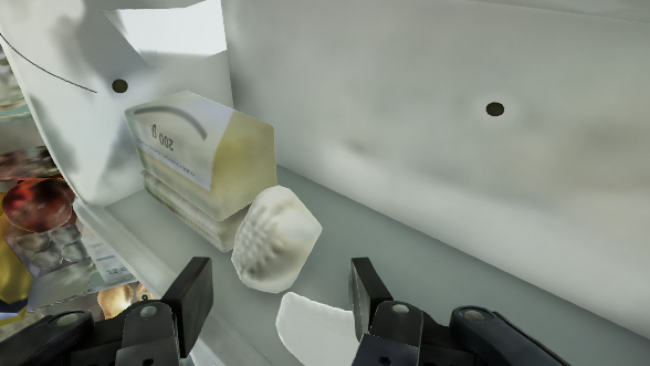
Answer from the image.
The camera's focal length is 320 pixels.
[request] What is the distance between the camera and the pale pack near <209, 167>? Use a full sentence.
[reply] The range from the camera to the pale pack near <209, 167> is 14.3cm.
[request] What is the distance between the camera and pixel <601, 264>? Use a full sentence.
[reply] The range from the camera to pixel <601, 264> is 14.5cm.
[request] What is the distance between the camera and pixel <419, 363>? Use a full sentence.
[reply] The range from the camera to pixel <419, 363> is 8.8cm.
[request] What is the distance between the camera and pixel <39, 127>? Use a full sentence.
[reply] The range from the camera to pixel <39, 127> is 16.6cm.
